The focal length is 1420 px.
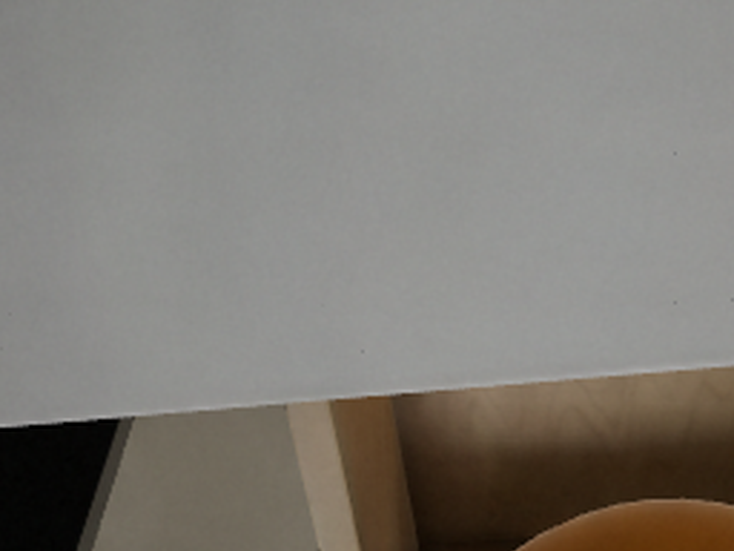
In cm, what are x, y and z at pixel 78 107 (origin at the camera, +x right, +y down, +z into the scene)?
(-5.0, -2.9, 25.0)

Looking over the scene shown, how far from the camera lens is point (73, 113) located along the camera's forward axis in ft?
0.822

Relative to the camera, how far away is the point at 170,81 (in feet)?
0.805

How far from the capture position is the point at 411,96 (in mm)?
243

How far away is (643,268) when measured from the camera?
26.1cm

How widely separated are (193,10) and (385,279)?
63 millimetres

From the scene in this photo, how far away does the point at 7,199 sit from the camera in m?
0.262

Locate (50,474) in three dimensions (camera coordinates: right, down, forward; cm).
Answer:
(-19.1, 12.0, 88.5)

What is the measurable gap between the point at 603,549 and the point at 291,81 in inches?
6.31

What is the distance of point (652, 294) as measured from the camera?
0.264 meters

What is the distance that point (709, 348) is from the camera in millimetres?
270

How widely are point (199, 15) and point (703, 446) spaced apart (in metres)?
0.318

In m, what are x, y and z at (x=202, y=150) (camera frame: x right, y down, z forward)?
(-0.029, -0.022, 0.253)

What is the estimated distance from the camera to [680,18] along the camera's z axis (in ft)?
0.757

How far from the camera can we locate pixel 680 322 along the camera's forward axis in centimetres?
26.7
